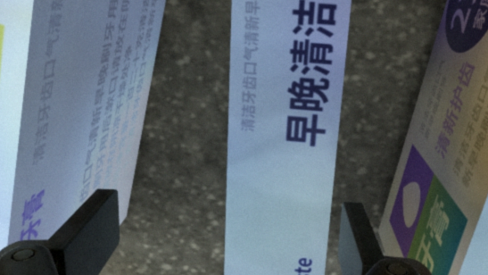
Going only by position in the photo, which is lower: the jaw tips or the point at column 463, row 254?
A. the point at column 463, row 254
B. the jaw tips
A.
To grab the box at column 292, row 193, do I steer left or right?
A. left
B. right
B.
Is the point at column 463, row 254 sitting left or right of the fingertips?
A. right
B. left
A.
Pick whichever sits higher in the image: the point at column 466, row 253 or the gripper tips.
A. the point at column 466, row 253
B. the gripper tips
B.
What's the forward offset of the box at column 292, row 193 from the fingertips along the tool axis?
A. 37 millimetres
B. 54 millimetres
A.
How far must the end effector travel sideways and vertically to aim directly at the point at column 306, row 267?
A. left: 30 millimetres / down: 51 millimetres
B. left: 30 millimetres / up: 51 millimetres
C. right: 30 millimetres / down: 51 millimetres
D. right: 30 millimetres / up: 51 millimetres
C.
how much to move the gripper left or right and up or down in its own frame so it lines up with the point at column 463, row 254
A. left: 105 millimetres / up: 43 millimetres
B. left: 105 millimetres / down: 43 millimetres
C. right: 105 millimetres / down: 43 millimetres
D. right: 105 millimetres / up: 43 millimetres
C.
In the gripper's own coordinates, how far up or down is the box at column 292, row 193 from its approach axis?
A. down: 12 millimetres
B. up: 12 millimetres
A.
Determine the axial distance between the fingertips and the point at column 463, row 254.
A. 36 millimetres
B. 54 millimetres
A.
